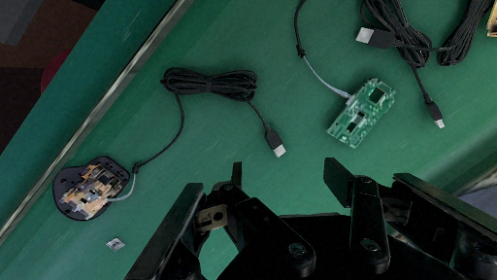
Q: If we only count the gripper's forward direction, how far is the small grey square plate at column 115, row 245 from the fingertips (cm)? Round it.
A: Roughly 8 cm.
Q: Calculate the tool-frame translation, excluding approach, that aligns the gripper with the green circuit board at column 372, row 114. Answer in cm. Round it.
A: 11 cm right, 3 cm up.
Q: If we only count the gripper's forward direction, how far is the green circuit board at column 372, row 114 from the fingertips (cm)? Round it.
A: Roughly 7 cm.
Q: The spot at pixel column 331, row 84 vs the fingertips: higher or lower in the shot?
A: Higher.
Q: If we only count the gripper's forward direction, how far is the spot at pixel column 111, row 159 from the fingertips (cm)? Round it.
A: Roughly 8 cm.
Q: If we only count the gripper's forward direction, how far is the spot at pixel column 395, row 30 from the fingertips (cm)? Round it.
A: Roughly 7 cm.
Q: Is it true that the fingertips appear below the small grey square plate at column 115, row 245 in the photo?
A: No.
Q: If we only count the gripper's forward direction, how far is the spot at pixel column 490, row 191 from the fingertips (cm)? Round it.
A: Roughly 7 cm.
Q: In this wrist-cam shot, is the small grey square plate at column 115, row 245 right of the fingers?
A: No.
